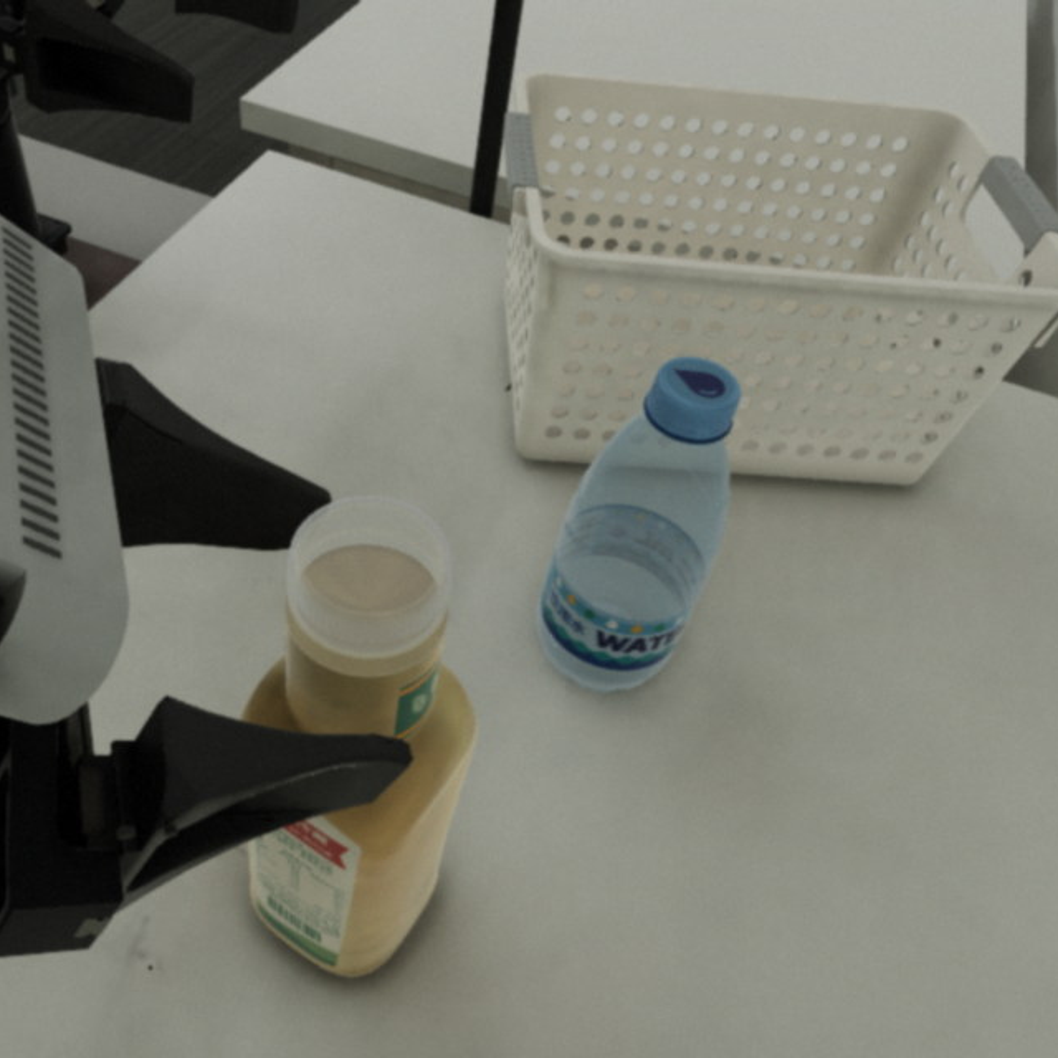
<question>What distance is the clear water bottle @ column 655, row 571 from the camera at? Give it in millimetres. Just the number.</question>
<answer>388</answer>
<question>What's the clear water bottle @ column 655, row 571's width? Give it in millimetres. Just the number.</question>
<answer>62</answer>
